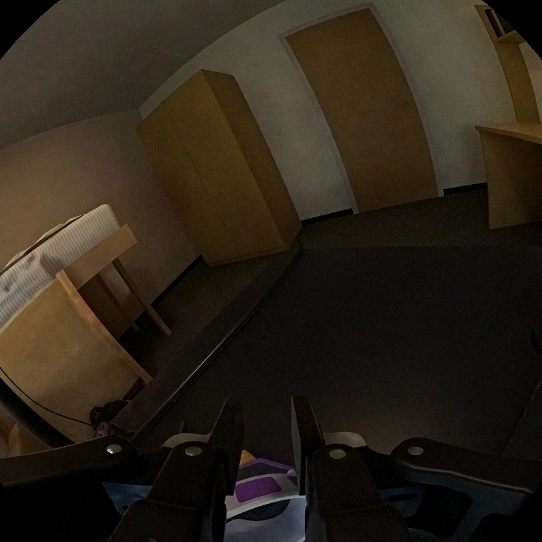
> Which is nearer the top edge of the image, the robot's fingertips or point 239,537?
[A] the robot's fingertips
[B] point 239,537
[A] the robot's fingertips
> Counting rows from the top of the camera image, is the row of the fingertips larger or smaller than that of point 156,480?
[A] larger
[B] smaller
[B] smaller
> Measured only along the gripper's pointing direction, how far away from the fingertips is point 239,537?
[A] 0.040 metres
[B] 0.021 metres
[B] 0.021 metres
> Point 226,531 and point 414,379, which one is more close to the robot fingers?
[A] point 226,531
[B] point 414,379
[A] point 226,531
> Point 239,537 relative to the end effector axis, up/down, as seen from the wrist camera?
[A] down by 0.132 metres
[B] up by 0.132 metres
[A] down by 0.132 metres
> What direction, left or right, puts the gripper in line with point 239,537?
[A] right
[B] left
[B] left
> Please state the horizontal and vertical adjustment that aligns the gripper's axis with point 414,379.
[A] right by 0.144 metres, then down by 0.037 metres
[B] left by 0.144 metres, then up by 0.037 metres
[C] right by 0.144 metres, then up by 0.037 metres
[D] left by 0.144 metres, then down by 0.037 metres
[A] right by 0.144 metres, then down by 0.037 metres
